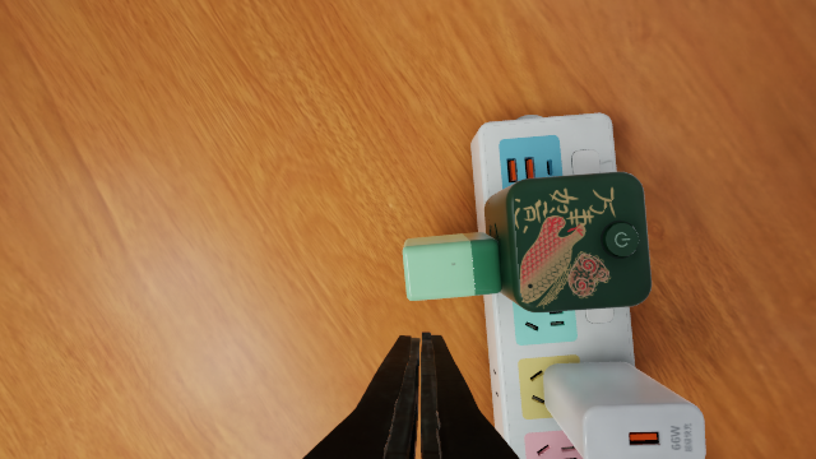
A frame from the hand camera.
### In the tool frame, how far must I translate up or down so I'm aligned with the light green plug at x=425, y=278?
down 2.6 centimeters

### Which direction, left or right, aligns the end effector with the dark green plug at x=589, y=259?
right

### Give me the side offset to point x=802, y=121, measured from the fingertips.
right 24.2 centimeters

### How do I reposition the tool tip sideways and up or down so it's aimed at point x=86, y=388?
left 21.8 centimeters, down 12.7 centimeters

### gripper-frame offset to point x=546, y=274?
right 5.0 centimeters, down 1.4 centimeters, forward 6.2 centimeters

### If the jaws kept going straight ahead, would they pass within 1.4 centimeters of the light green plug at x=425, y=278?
no

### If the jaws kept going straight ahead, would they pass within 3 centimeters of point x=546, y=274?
no

